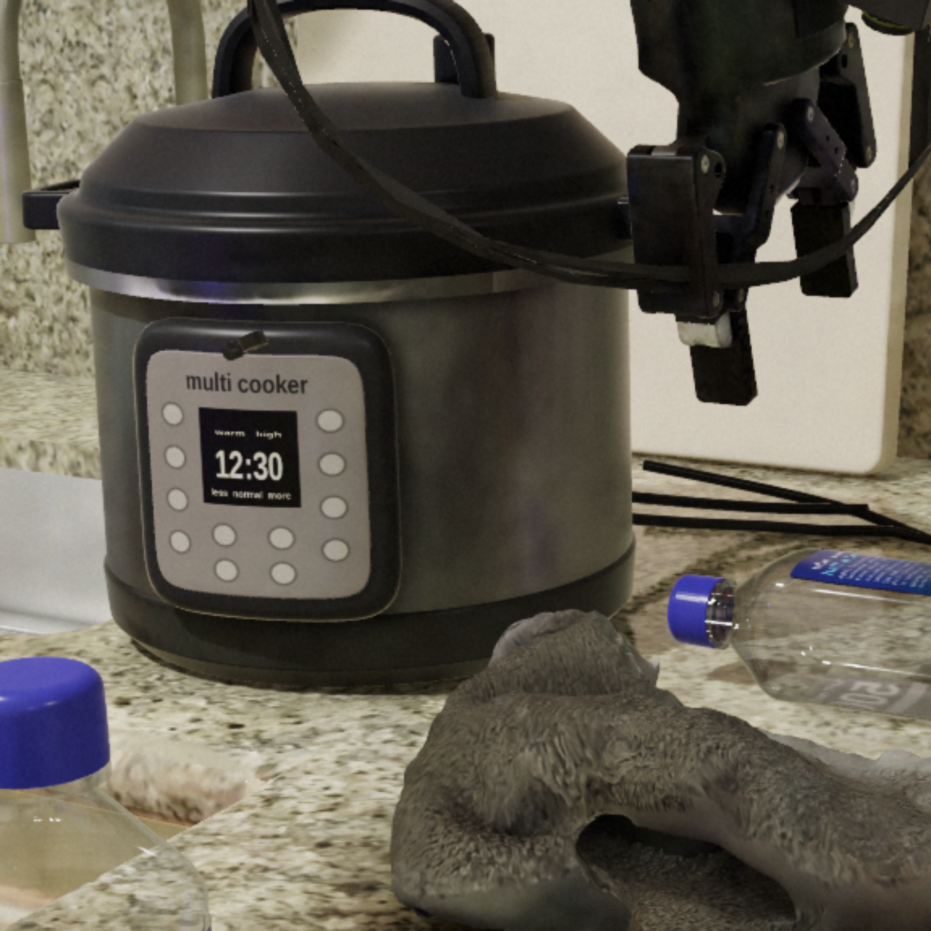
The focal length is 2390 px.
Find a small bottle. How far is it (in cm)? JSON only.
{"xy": [863, 636], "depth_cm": 98.6}
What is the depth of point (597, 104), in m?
1.48
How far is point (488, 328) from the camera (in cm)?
102.8
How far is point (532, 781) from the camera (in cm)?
79.4
